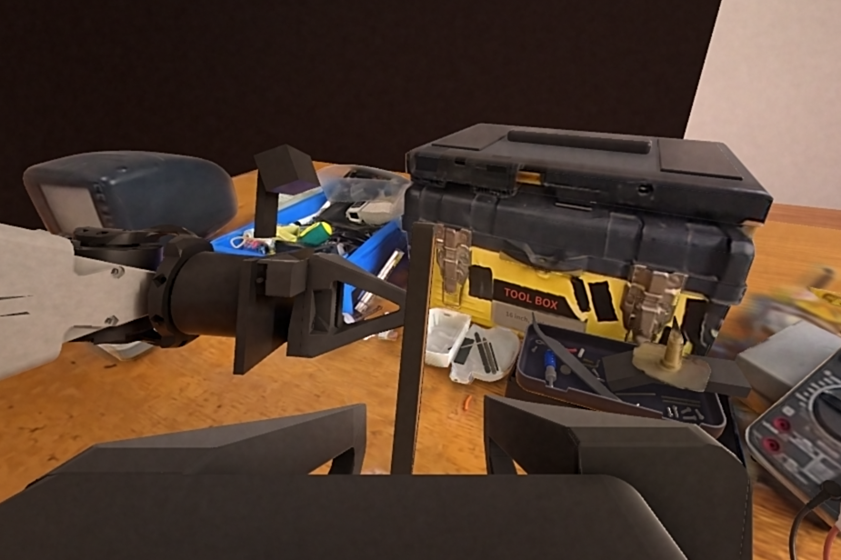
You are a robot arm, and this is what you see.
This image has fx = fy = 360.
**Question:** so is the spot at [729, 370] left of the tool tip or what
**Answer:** no

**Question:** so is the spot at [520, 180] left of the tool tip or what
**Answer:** no

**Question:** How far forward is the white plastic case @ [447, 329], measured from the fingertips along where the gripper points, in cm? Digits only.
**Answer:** 35.2

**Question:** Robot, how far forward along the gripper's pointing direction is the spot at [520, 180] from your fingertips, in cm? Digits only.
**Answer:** 26.6

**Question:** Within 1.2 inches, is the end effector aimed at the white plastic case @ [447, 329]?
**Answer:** no

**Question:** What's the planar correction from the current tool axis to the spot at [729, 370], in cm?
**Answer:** right 25.7 / down 6.4

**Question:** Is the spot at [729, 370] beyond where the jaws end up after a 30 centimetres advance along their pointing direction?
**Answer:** no

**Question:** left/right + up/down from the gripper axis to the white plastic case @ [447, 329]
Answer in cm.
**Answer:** right 0.7 / down 6.6

